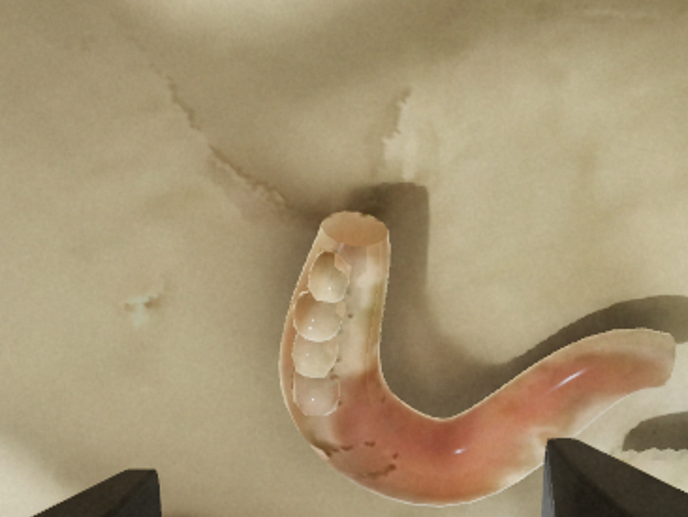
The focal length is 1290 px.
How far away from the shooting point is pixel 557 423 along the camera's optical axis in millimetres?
177

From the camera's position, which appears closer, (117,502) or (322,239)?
(117,502)

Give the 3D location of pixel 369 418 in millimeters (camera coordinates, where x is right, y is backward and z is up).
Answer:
(3, -176, -22)

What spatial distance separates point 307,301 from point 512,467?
0.04 meters

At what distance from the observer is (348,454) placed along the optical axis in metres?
0.18

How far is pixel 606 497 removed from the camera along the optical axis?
8.6cm

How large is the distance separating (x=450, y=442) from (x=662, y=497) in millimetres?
97

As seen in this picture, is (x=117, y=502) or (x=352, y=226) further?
(x=352, y=226)

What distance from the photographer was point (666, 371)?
17.5cm

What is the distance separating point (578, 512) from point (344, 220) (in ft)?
0.24

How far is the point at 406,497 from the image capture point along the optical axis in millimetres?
185

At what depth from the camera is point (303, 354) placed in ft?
0.54

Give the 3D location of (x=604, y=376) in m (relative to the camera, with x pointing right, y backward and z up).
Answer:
(0.035, -0.174, -0.016)

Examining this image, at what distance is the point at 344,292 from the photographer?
160 mm

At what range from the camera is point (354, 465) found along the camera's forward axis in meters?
0.18

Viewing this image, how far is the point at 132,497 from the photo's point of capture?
102mm

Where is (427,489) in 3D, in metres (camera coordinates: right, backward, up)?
(0.012, -0.183, -0.032)

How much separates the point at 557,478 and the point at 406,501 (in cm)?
8.3
